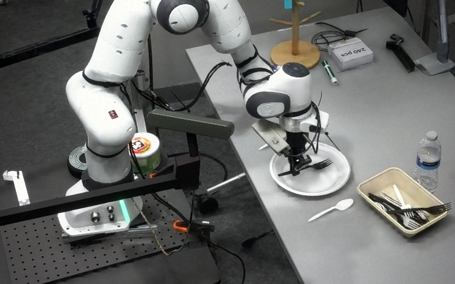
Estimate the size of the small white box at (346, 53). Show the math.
Actual span ≈ 12.4 cm
Opposite edges: (331, 58), (368, 47)
Span in the image = √((368 - 331)² + (58 - 47)²) = 39 px
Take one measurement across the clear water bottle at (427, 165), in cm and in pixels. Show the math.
Actual span ≈ 5.9 cm
Opposite edges: (416, 164), (438, 167)
Span in the image = √((438 - 416)² + (167 - 164)²) = 22 px
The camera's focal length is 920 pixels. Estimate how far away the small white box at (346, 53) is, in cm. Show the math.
Distance from the camera = focal length × actual span / span in the image = 920 × 12.4 / 39 = 292.5 cm
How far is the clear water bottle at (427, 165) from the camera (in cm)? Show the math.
Distance from the camera = focal length × actual span / span in the image = 920 × 5.9 / 22 = 246.7 cm
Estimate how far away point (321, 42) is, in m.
3.073
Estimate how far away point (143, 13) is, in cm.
207.8
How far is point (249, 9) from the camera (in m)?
3.742
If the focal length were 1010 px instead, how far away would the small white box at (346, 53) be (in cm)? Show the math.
Distance from the camera = focal length × actual span / span in the image = 1010 × 12.4 / 39 = 321.1 cm
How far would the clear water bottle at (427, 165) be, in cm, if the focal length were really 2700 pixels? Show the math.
Distance from the camera = focal length × actual span / span in the image = 2700 × 5.9 / 22 = 724.1 cm
